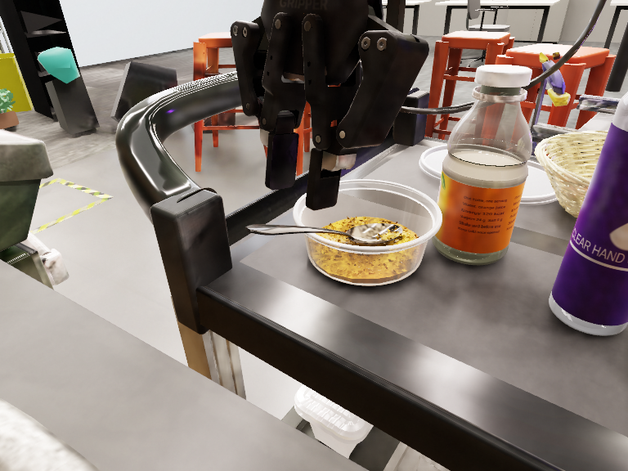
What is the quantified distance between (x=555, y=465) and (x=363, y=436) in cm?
32.0

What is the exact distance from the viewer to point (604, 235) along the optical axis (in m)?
0.24

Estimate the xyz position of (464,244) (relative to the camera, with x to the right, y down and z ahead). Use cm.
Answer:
(11.8, 0.7, 32.9)

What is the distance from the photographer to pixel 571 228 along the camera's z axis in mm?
386

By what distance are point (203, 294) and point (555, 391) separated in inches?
9.29

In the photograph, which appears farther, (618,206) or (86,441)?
(618,206)

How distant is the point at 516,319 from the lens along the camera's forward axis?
0.29 meters

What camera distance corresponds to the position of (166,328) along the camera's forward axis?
1455mm

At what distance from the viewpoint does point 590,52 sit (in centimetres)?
159.4

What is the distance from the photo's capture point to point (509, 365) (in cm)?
25.3

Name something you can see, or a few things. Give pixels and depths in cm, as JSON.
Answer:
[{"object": "spoon", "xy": [352, 234], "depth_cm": 35.1}, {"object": "clear plastic tub", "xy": [354, 266], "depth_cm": 30.7}]

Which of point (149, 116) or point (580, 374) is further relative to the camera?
point (149, 116)

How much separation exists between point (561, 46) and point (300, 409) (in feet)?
6.33

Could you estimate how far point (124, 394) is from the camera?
195 mm

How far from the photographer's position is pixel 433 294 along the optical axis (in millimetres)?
310

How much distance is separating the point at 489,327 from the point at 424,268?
0.07m

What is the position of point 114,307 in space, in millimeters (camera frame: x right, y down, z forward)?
(-741, 266, 1558)

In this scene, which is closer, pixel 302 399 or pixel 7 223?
pixel 7 223
